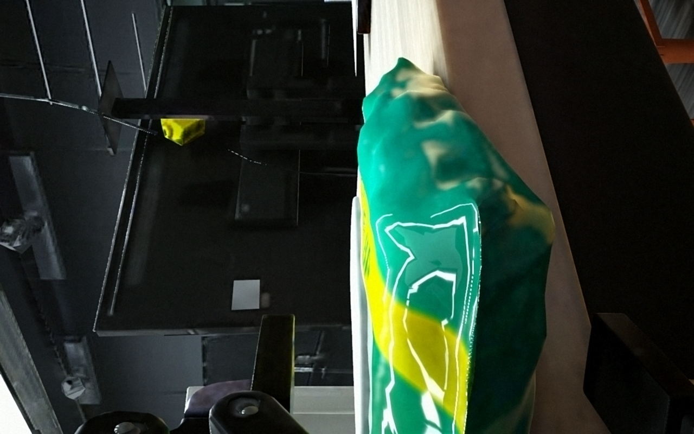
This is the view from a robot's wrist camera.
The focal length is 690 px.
- The spot at column 552, row 133 nearer to the lens than the spot at column 645, row 327?
= No
- Which has more distance from the camera: the spot at column 370, row 393 or the spot at column 231, row 202?
= spot at column 231, row 202
- The spot at column 552, row 133 to the spot at column 251, row 279, how far, in m? Just the number.
= 1.71
- i need the depth for the spot at column 214, row 226
In m, please. Just the number.
= 2.07
- Compute the depth of the spot at column 253, row 183 in camera coordinates. In m, please. Just the number.
= 2.14
